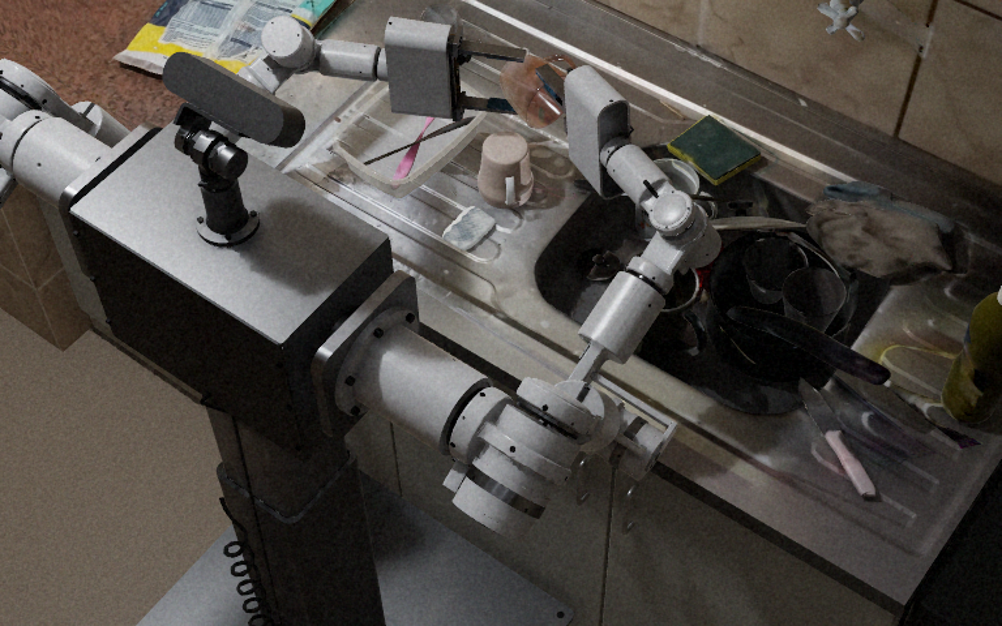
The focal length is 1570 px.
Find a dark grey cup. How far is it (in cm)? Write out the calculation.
Pixel: (813, 294)
Edge pixels: (783, 283), (840, 307)
Apparent size = sqrt((840 - 783)^2 + (307 - 283)^2) = 62 px
Real size ≈ 8.9 cm
Depth = focal length * real size / apparent size = 1570 * 8.9 / 62 = 225.4 cm
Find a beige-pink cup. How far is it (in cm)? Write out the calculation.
Pixel: (513, 171)
Edge pixels: (504, 132), (504, 208)
Apparent size = 208 - 132 = 76 px
Real size ≈ 11.3 cm
Depth = focal length * real size / apparent size = 1570 * 11.3 / 76 = 233.4 cm
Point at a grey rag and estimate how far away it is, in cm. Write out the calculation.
Pixel: (866, 230)
Edge pixels: (810, 235), (941, 243)
Apparent size = sqrt((941 - 810)^2 + (243 - 235)^2) = 131 px
Real size ≈ 18.7 cm
Depth = focal length * real size / apparent size = 1570 * 18.7 / 131 = 224.1 cm
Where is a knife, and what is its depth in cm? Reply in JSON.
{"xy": [808, 391], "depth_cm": 210.8}
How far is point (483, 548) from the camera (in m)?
2.694
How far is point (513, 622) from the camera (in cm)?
256.2
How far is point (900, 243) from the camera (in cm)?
221.2
